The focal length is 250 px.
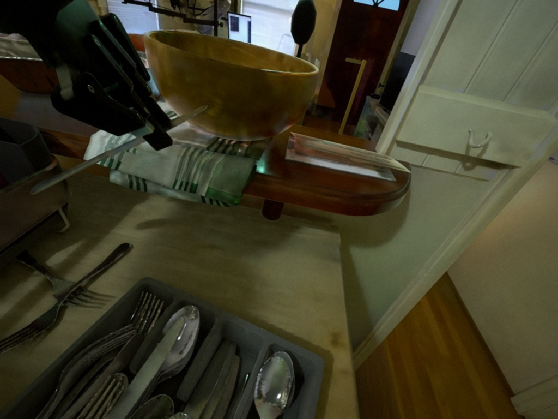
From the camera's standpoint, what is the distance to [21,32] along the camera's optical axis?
0.154 metres

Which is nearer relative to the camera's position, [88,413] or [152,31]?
[88,413]

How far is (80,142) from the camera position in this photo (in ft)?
1.237

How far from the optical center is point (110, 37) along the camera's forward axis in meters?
0.204

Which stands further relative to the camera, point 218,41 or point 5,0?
point 218,41

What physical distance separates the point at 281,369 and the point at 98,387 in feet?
0.620

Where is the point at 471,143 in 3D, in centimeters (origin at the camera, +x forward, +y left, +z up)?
(43.3, -33.8, 11.6)

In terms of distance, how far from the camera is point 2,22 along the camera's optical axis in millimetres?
149

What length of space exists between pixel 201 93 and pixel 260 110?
81 mm

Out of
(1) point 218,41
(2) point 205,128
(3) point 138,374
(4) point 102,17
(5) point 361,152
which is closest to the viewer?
(4) point 102,17

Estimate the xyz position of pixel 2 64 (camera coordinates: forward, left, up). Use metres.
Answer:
(0.410, 0.460, 0.242)

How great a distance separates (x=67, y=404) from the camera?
23.9 centimetres

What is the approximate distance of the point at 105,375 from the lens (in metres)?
0.258

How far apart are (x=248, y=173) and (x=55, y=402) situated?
1.042ft

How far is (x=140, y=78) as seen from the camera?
239 millimetres

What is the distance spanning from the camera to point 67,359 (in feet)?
0.824

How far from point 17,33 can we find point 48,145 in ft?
0.979
